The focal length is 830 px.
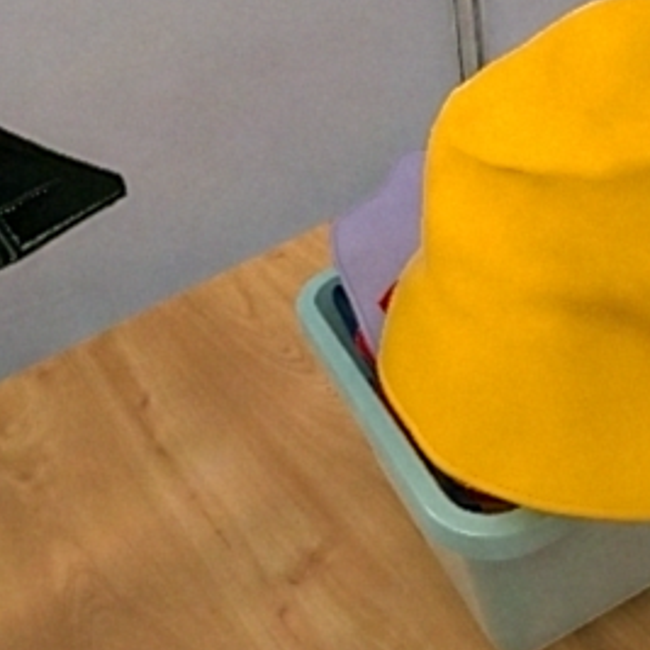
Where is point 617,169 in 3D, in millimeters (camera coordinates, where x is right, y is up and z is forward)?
(105, 56, 285)

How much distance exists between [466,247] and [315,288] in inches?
6.57

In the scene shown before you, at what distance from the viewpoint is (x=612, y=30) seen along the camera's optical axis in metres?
0.294

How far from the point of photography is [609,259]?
0.965ft

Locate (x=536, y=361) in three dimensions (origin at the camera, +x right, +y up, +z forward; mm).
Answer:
(80, -13, 306)

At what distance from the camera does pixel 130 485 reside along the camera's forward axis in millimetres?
589

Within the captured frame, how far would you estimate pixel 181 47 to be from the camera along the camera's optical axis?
73.0 centimetres

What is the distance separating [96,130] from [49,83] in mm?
55

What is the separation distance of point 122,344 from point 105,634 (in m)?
0.270

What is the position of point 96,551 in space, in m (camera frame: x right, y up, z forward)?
(-0.142, -0.142, 0.551)

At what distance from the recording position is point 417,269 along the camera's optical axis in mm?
365

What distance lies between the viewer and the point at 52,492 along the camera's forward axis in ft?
1.965

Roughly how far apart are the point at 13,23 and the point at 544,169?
516mm

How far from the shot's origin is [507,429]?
30.7 cm

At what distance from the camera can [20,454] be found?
636mm

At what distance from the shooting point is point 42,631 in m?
0.514
